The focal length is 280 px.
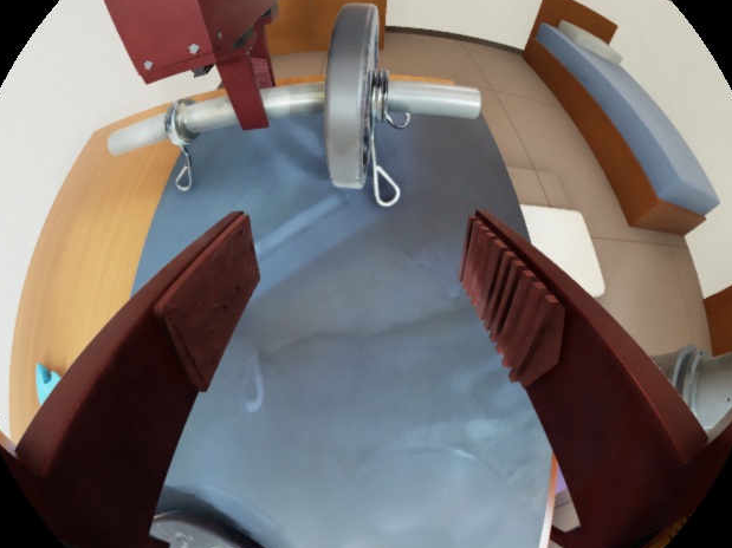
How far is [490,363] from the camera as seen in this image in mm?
188

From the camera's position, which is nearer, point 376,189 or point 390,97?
point 390,97

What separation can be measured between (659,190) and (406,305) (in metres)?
1.800

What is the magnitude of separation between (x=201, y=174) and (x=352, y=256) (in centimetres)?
19.1

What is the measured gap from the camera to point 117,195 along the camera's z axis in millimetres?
245

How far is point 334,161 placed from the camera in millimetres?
160

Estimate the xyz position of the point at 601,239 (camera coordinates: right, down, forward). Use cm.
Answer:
(124.3, -17.9, 111.4)

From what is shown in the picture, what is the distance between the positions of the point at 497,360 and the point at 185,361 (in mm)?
203

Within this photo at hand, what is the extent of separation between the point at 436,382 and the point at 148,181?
36.5 cm

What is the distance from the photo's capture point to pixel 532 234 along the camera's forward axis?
1.017 m

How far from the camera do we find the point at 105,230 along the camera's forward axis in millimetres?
226

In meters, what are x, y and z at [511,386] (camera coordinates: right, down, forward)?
(0.109, 0.085, 0.181)

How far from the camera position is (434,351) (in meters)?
0.191

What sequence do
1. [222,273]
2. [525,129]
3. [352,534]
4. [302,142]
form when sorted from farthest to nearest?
[525,129], [302,142], [352,534], [222,273]

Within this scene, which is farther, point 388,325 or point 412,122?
point 412,122

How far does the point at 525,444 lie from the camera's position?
0.163 metres

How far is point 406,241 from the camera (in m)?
0.223
